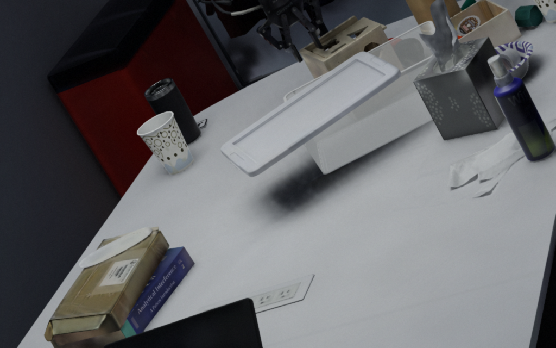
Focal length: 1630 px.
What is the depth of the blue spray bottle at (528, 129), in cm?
280.3
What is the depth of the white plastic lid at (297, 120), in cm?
303.2
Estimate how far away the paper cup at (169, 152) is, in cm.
360.7
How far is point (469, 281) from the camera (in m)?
2.445
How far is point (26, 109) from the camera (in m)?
4.874
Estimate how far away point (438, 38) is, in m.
2.875
